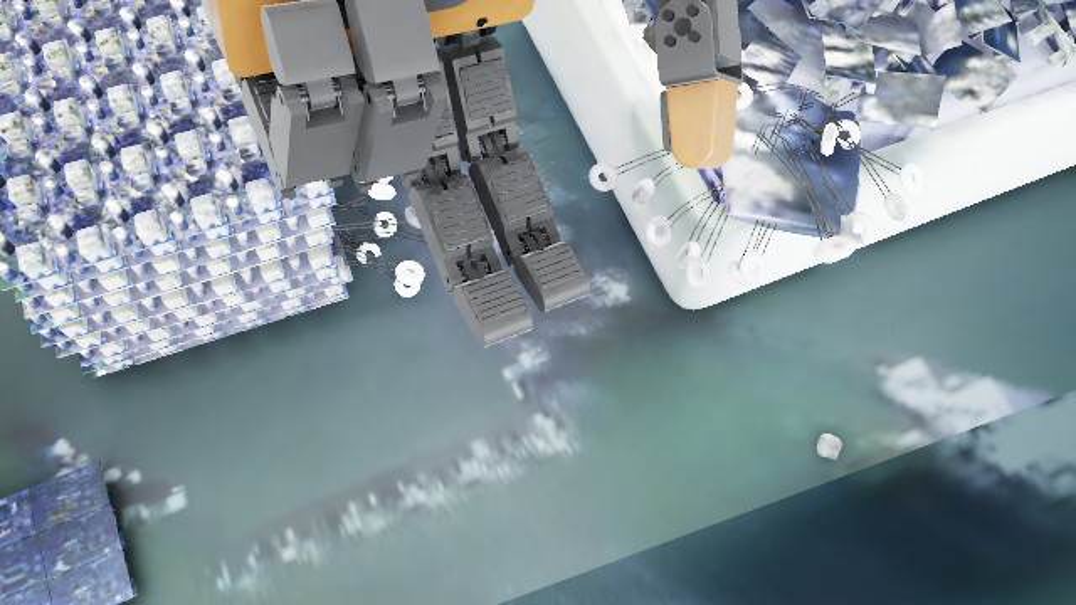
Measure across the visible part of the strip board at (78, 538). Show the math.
Actual span ~ 2.7 cm
Edge pixels: (71, 521), (88, 564)
Span in the image = sqrt((88 - 71)**2 + (564 - 521)**2) = 46 px
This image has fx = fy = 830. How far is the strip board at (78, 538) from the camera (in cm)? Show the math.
Depth = focal length * actual span / span in the image = 830 * 2.7 / 46 = 48.7 cm
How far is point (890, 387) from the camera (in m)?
0.534
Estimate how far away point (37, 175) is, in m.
0.421
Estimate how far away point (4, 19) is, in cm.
45.3
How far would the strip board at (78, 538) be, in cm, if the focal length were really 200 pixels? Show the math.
Depth = focal length * actual span / span in the image = 200 * 2.7 / 46 = 11.7 cm
